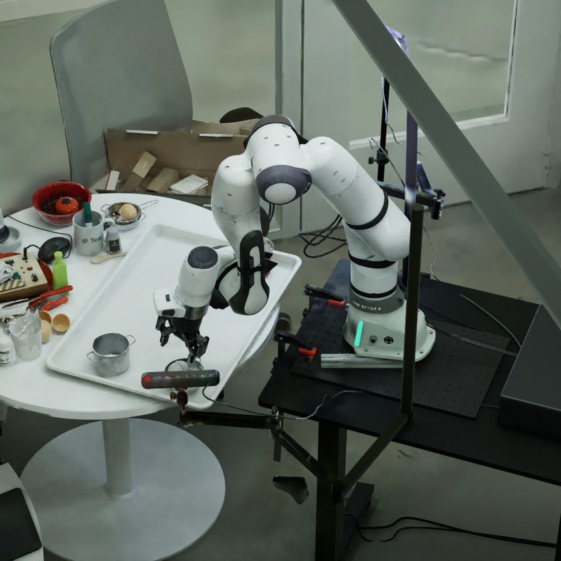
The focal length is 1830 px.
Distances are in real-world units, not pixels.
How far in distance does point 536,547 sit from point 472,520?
0.20 m

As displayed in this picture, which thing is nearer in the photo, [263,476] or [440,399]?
[440,399]

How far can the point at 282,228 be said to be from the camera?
20.281ft

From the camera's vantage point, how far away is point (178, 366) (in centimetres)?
450.0

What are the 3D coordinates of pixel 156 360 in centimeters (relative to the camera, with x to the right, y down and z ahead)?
(-31.2, 20.1, 461.0)

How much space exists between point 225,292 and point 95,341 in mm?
456

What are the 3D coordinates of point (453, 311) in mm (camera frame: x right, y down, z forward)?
(434, 77, 4583)

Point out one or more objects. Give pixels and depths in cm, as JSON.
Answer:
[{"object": "red bowl", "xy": [46, 193], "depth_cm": 511.8}, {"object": "small grey shaker", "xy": [113, 245], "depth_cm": 493.9}, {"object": "white printed mug", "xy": [85, 236], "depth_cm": 490.8}, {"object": "steel pot", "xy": [113, 353], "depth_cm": 462.8}]

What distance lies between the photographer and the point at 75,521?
516.6 centimetres

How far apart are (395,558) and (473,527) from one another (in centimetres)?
25.4

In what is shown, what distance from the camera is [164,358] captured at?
15.142ft

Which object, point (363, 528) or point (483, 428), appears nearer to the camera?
point (483, 428)

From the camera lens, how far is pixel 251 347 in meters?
4.66

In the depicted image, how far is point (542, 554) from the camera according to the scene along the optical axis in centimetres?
508.7

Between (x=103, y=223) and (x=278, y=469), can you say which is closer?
(x=103, y=223)

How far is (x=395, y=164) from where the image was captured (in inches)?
242.78

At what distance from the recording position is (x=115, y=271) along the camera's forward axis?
4851 mm

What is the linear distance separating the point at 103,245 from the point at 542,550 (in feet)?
4.87
